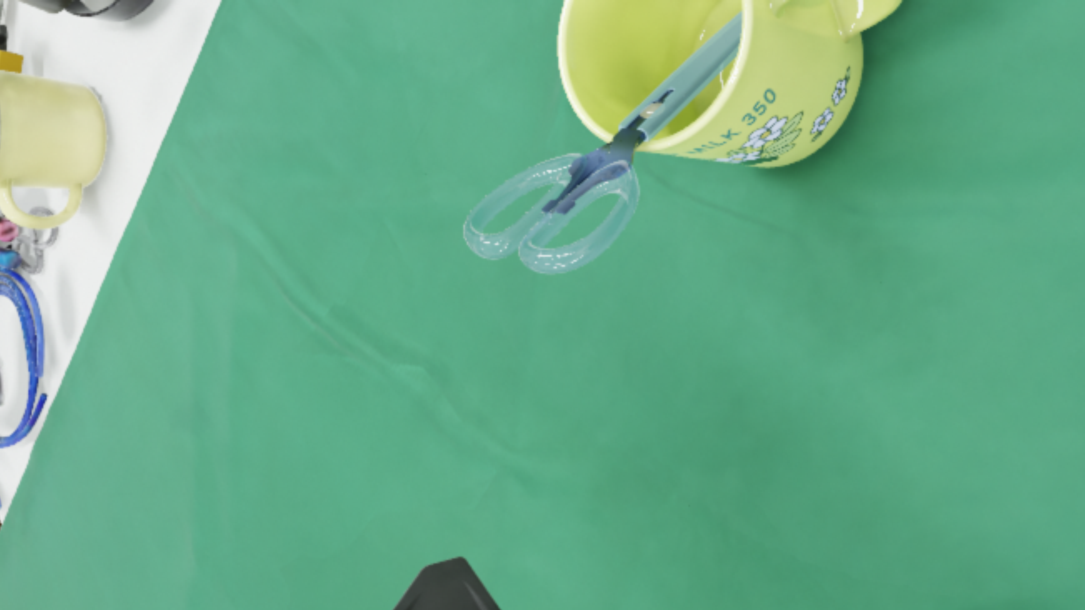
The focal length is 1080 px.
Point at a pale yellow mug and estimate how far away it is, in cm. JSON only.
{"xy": [44, 130], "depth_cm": 82.2}
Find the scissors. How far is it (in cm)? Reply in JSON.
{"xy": [607, 160], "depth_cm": 38.8}
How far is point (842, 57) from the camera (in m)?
0.426
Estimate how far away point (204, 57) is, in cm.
73.5
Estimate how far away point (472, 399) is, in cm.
59.3
